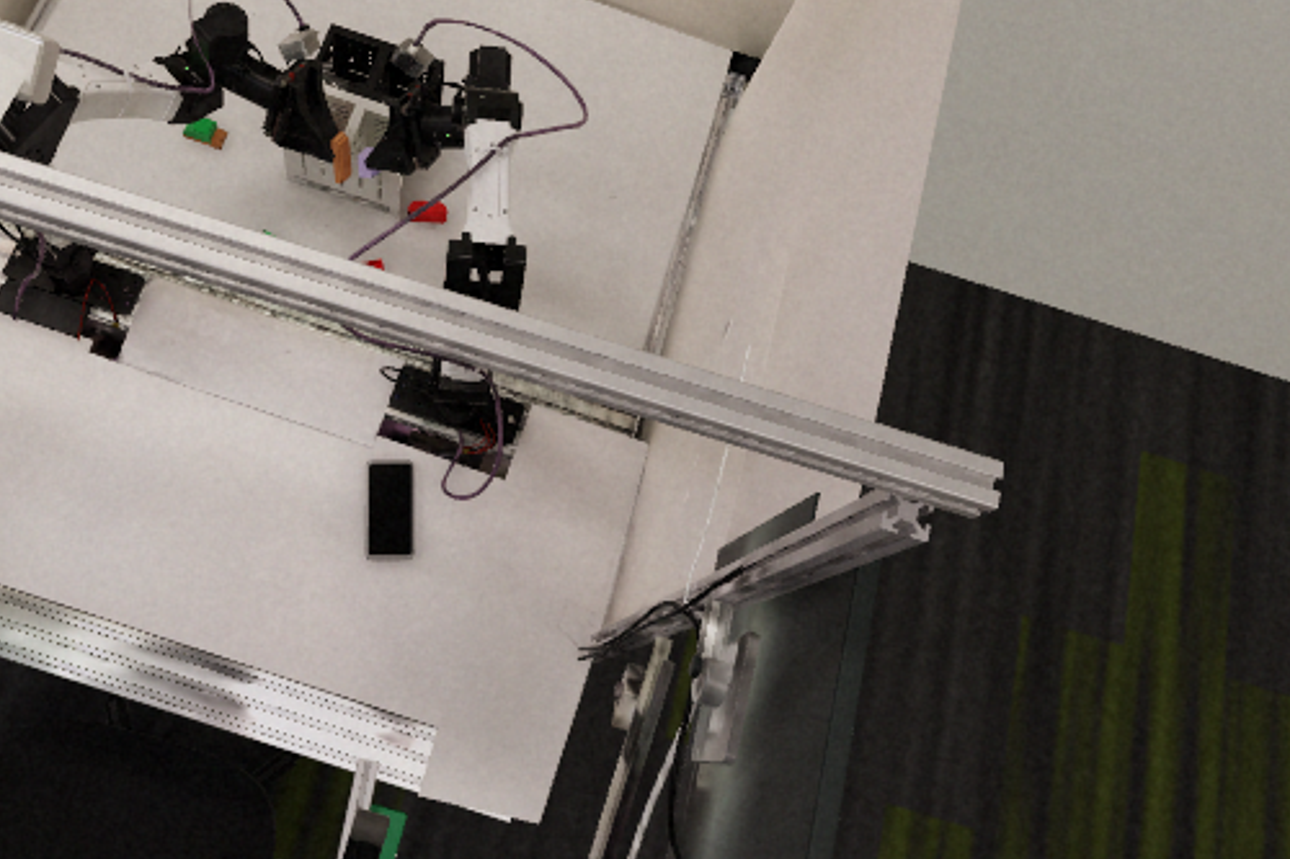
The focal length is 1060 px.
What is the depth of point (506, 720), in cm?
151.2
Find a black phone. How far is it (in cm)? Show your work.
Pixel: (385, 517)
Edges: (389, 459), (389, 559)
Span in pixels = 559 - 459 = 100 px
Real span: about 15.1 cm
Distance = focal length * real span / span in pixels = 1060 * 15.1 / 100 = 160.1 cm
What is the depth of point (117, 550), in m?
1.514
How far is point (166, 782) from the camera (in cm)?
169.4
